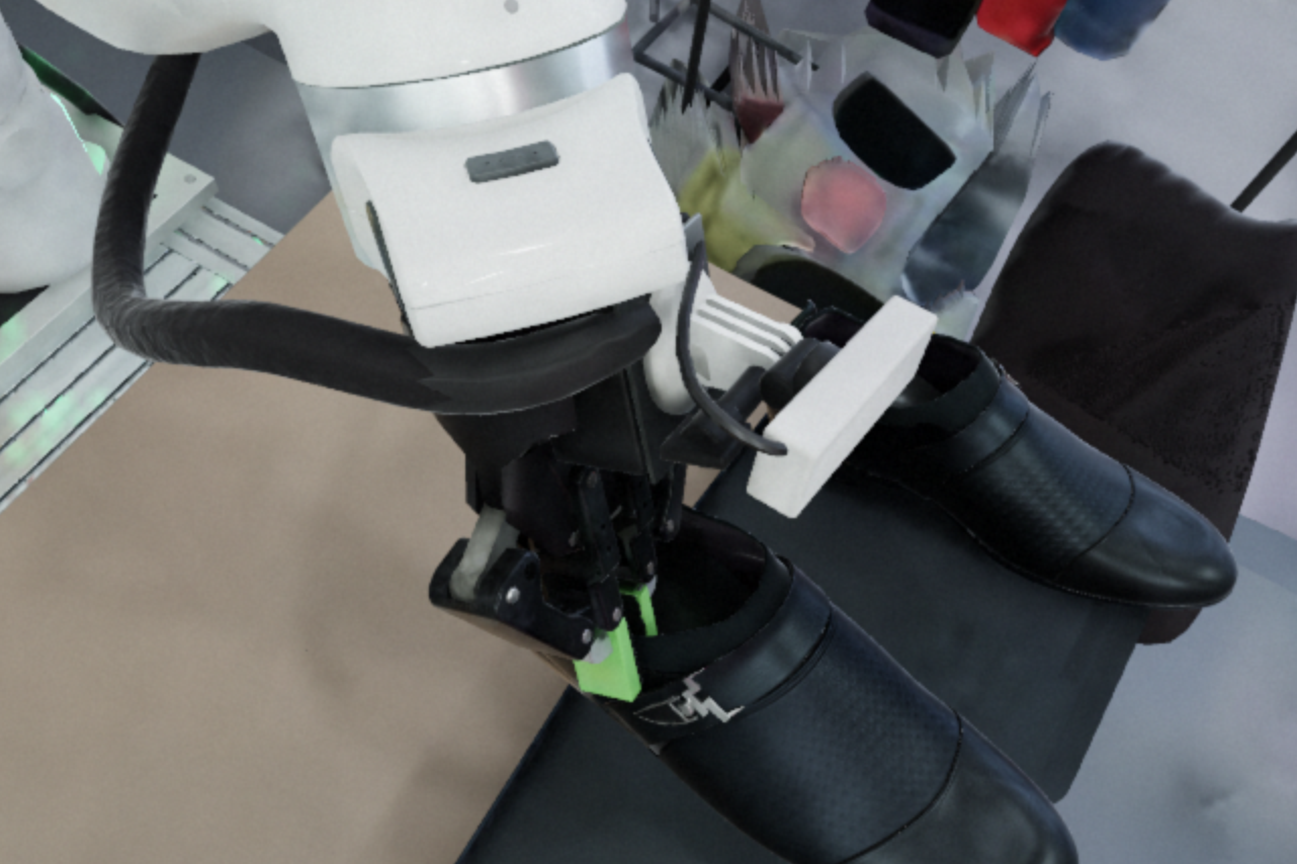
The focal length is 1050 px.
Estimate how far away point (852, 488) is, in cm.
63.0
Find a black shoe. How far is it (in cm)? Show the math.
Pixel: (1091, 506)
Endpoints: (1011, 571), (1079, 439)
Apparent size = sqrt((1079 - 1011)^2 + (571 - 439)^2) = 148 px
Actual size ≈ 8.1 cm
Depth = focal length * actual size / apparent size = 1050 * 8.1 / 148 = 57.5 cm
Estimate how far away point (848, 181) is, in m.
1.818
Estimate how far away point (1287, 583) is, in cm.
182.9
